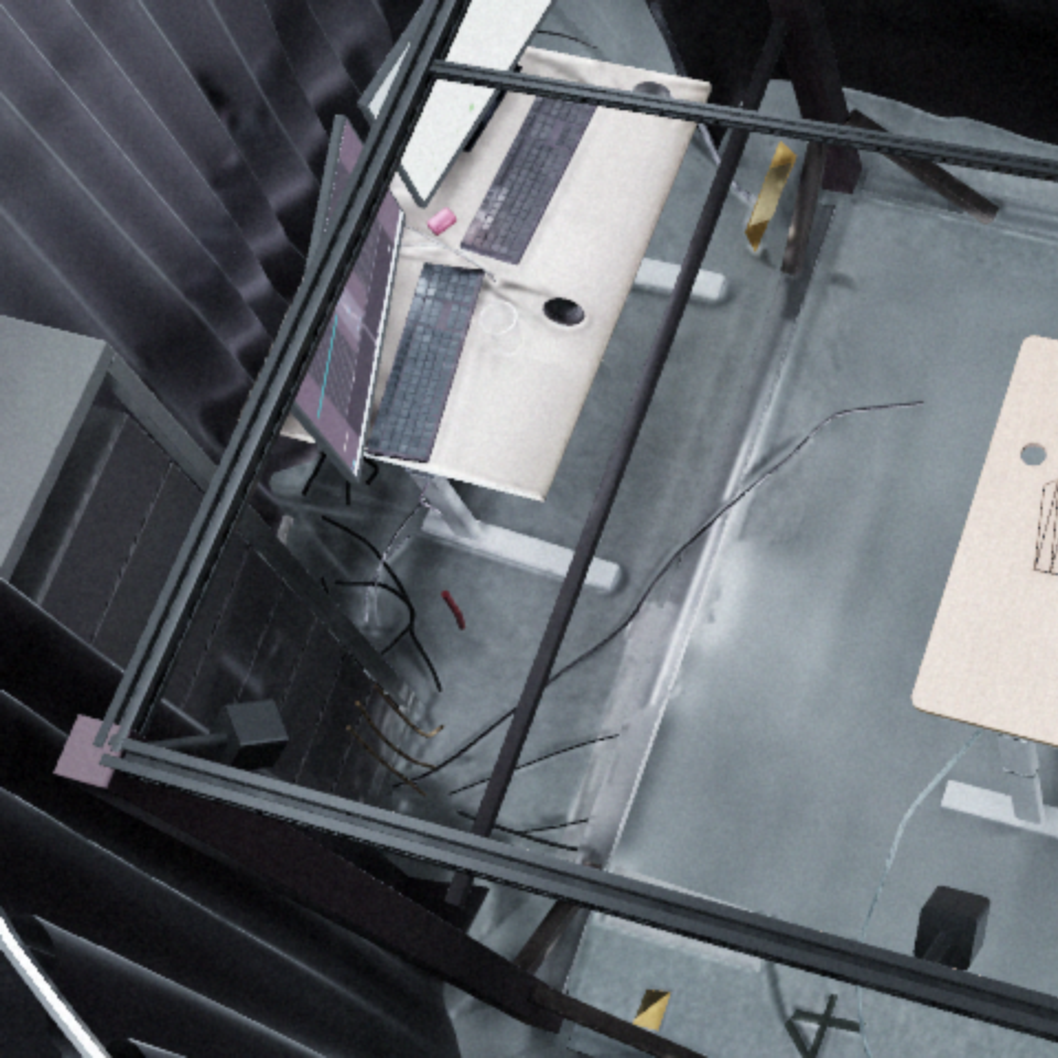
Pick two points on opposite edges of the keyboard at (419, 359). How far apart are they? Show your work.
Real size: about 13.0 cm
Edge pixels: (395, 352), (455, 371)
Size in the image = sqrt((455 - 395)^2 + (371 - 352)^2) = 63 px
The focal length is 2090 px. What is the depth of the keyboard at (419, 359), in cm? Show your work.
Depth = focal length * real size / size in the image = 2090 * 13.0 / 63 = 431.3 cm
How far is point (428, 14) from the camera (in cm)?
292.8
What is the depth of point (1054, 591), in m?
3.882
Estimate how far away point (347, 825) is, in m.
2.464
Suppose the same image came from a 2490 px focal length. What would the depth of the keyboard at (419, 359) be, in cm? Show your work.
Depth = focal length * real size / size in the image = 2490 * 13.0 / 63 = 513.8 cm
